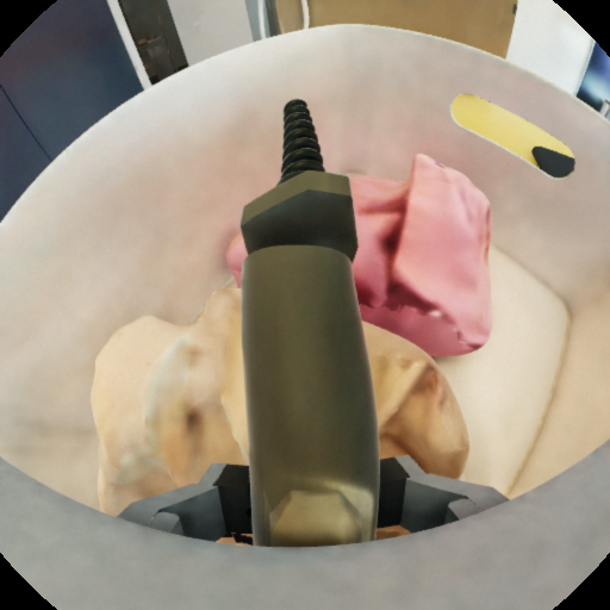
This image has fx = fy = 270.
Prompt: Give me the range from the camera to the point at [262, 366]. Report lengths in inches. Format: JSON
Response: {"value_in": 2.2}

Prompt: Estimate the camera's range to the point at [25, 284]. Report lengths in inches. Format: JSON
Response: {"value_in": 3.1}

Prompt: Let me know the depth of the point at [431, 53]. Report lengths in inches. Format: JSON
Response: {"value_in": 4.5}

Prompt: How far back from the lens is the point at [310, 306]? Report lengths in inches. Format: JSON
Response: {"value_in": 2.3}

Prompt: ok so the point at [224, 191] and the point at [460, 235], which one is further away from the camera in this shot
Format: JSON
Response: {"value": "point at [224, 191]"}

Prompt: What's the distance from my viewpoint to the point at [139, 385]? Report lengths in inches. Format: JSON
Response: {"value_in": 3.5}

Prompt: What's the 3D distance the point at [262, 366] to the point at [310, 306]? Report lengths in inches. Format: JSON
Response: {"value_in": 0.6}

